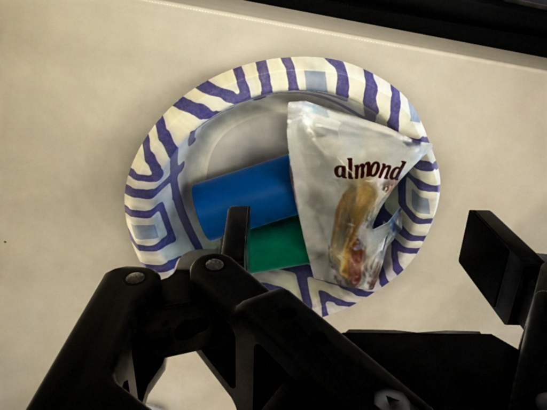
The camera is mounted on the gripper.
[INFO] larger camera distance pixel x=95, y=402 or the snack bag at x=340, y=155: snack bag at x=340, y=155
[INFO] farther from lens, pixel x=341, y=339 or pixel x=112, y=258: pixel x=112, y=258
[INFO] true distance pixel x=348, y=409 to pixel x=472, y=401 (centimeters): 2.5
[INFO] closer to camera (pixel x=472, y=401 vs pixel x=512, y=85): pixel x=472, y=401
[INFO] pixel x=348, y=409 depth from viewpoint (centimeters): 7.0
[INFO] pixel x=77, y=390 z-depth (centimeters): 7.6
